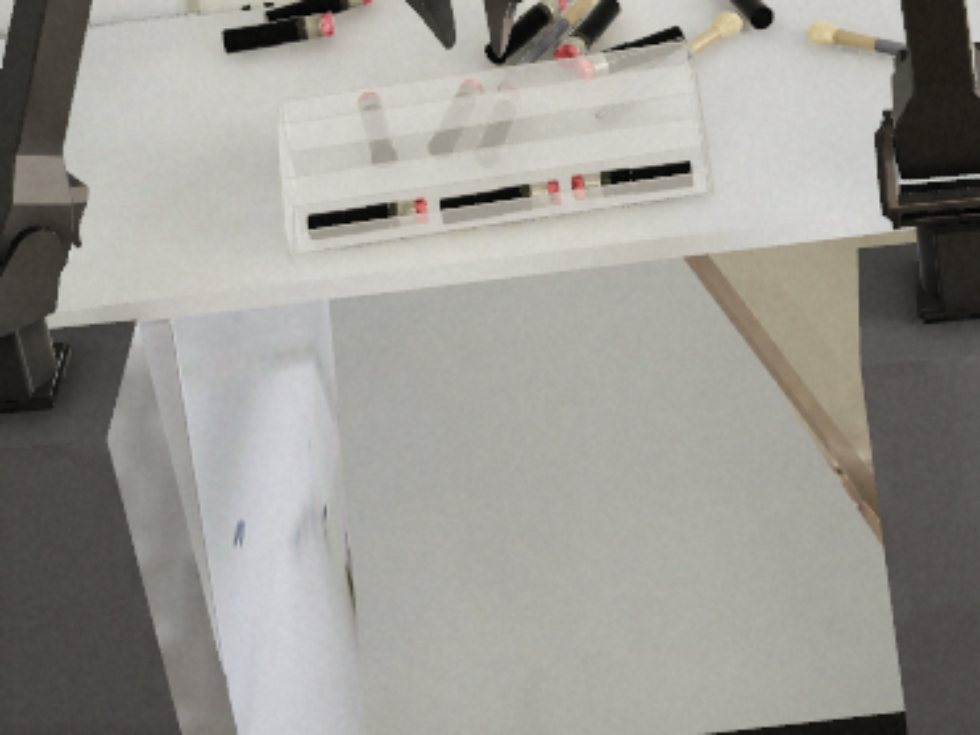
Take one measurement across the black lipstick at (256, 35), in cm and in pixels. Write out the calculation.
Real size ≈ 3.9 cm
Edge pixels: (224, 41), (276, 33)
Size in the image = √((276 - 224)² + (41 - 33)²) = 53 px
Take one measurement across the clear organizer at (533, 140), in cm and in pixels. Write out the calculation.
Real size ≈ 28.9 cm
Edge pixels: (279, 181), (703, 117)
Size in the image = √((703 - 279)² + (181 - 117)²) = 429 px
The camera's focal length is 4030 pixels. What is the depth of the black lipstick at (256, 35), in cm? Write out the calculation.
Depth = focal length × real size / size in the image = 4030 × 3.9 / 53 = 296.5 cm
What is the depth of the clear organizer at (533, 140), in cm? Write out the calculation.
Depth = focal length × real size / size in the image = 4030 × 28.9 / 429 = 271.5 cm
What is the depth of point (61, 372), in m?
2.611
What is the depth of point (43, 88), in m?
2.524
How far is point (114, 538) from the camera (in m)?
2.598
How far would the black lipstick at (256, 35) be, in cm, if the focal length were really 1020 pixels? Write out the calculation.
Depth = focal length × real size / size in the image = 1020 × 3.9 / 53 = 75.1 cm
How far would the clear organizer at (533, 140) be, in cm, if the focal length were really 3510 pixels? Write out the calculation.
Depth = focal length × real size / size in the image = 3510 × 28.9 / 429 = 236.5 cm
